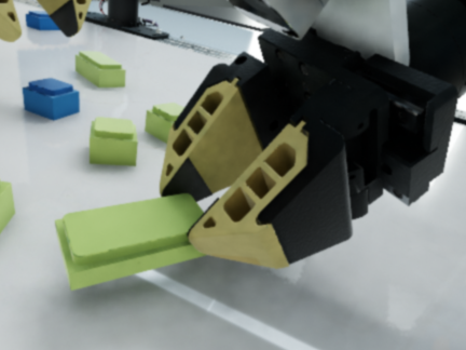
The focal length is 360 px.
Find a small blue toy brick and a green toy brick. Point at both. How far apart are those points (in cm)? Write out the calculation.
Small blue toy brick: pixel (45, 101), depth ≈ 29.2 cm
Green toy brick: pixel (147, 243), depth ≈ 14.2 cm
Offset across the image ≈ 14.8 cm
Depth offset = 29.2 - 14.2 = 15.0 cm
Straight-line distance = √(offset across the image² + depth offset²) = √(14.8² + 15.0²) = 21.1 cm
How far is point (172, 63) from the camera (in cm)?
55.9
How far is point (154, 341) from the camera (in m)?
0.141
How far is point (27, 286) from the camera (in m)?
0.153
